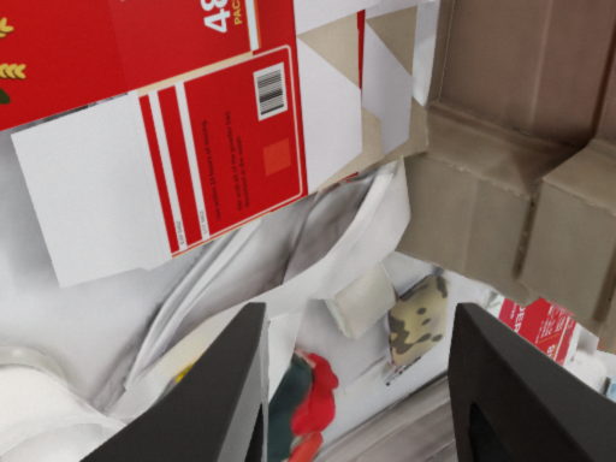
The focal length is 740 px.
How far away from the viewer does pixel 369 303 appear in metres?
0.512

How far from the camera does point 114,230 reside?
0.335m

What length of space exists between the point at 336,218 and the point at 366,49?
4.13 inches

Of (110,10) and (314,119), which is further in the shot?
(314,119)

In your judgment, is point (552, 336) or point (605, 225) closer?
point (605, 225)

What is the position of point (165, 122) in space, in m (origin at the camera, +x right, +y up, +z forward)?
(-0.064, 0.049, 0.329)

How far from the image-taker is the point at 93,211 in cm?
32.4

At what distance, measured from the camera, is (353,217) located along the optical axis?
1.475 ft

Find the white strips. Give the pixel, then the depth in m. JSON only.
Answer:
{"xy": [339, 227], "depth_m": 0.450}

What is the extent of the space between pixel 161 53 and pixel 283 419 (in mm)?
276

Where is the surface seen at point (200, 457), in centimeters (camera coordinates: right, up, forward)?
(-0.9, -1.9, 6.1)

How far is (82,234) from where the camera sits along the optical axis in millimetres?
326

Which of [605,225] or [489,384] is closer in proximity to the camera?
[489,384]

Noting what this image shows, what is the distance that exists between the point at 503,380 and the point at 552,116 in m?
0.394

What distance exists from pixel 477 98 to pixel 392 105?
81mm

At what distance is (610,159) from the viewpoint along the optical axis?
0.410m

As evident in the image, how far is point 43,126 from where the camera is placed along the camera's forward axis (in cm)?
29.4

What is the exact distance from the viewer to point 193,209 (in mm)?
359
